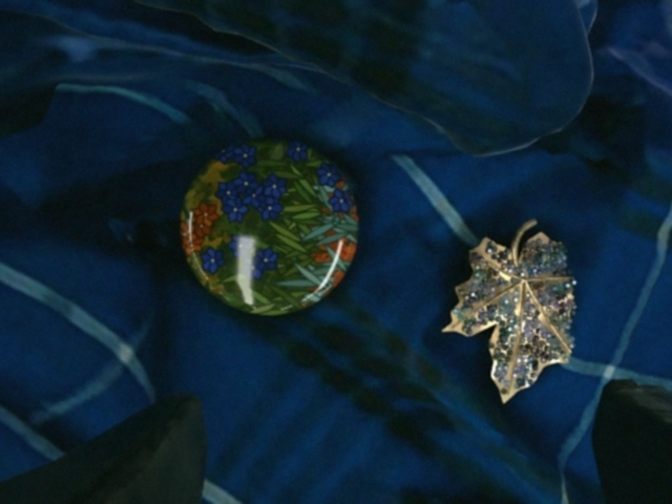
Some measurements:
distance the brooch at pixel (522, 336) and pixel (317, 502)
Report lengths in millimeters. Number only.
66
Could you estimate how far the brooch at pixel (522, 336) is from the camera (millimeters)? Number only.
220
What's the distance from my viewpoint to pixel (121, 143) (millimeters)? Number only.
226
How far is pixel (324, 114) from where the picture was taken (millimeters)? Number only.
222
